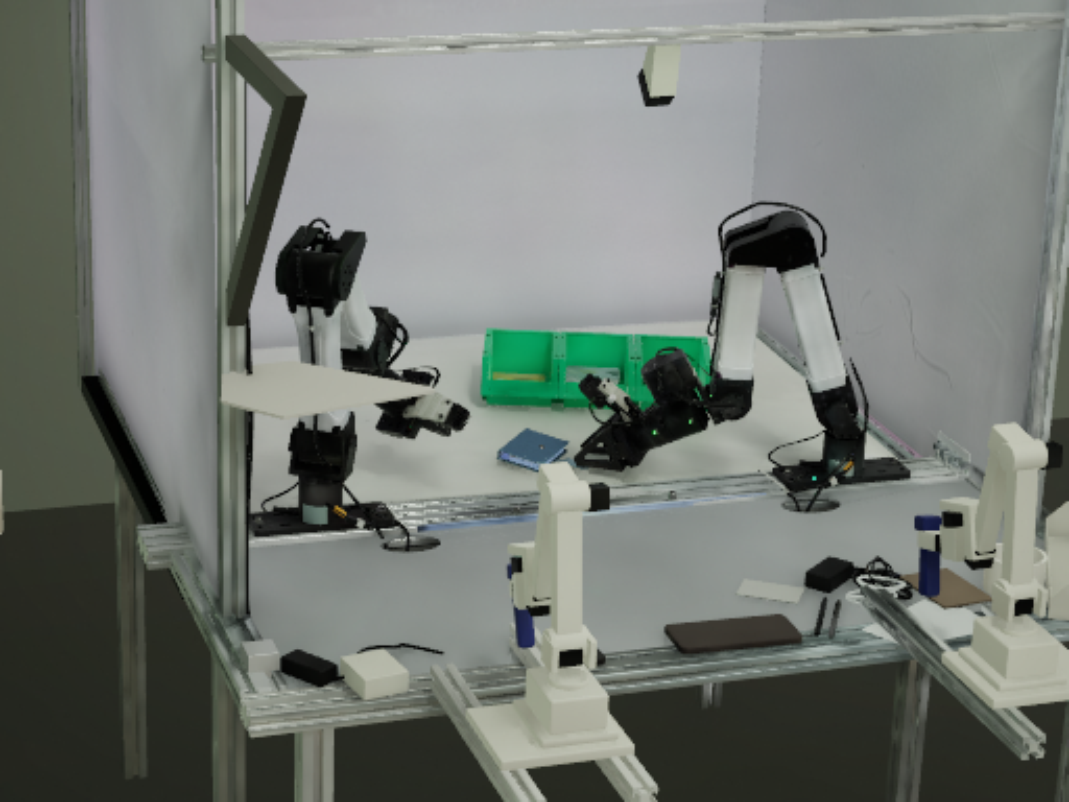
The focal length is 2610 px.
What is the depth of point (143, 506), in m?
3.83
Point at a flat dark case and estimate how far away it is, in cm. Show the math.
Location: (706, 638)
Opposite edges: (670, 640), (795, 628)
Apparent size = √((795 - 670)² + (640 - 628)²) = 126 px
True size ≈ 17.1 cm
Distance from the camera = focal length × true size / apparent size = 2610 × 17.1 / 126 = 354.2 cm
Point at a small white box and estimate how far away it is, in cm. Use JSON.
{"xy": [368, 673], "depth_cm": 316.3}
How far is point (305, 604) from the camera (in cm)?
341.3
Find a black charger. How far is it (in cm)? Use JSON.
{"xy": [836, 571], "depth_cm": 351.7}
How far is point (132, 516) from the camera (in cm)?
438.1
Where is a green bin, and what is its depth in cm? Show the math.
Location: (516, 358)
Opposite edges: (482, 366), (559, 369)
Apparent size = √((559 - 482)² + (369 - 366)²) = 77 px
True size ≈ 12.2 cm
Distance from the camera = focal length × true size / apparent size = 2610 × 12.2 / 77 = 413.5 cm
